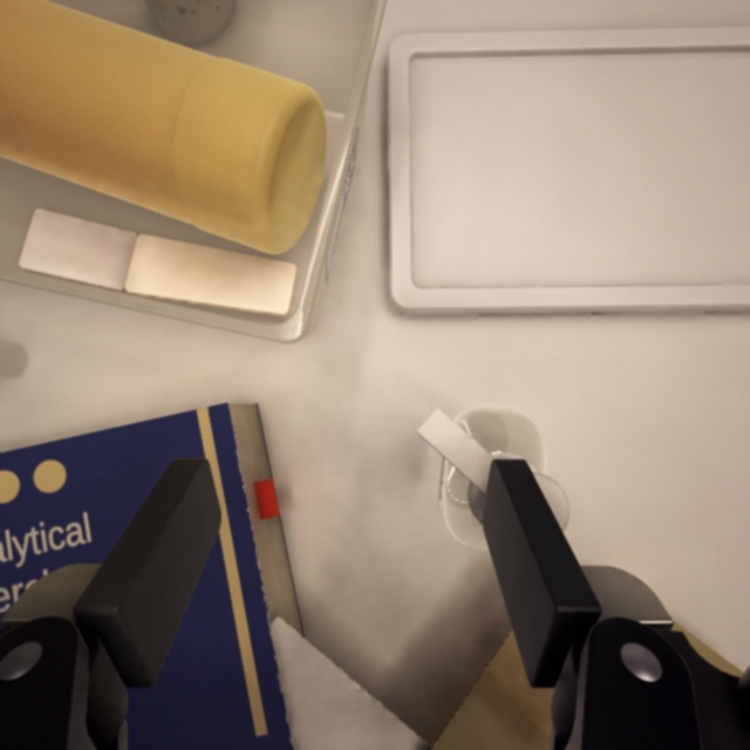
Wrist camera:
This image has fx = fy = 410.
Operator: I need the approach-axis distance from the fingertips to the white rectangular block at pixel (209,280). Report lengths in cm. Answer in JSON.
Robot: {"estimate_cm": 19.3}
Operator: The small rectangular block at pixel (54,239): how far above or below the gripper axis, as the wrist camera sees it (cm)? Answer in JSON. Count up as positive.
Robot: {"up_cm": 2.3}
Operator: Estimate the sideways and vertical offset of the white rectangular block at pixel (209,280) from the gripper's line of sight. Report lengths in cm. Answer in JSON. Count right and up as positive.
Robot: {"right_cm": -10.5, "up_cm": 0.0}
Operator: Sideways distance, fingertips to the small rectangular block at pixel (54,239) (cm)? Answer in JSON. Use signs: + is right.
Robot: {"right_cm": -21.5}
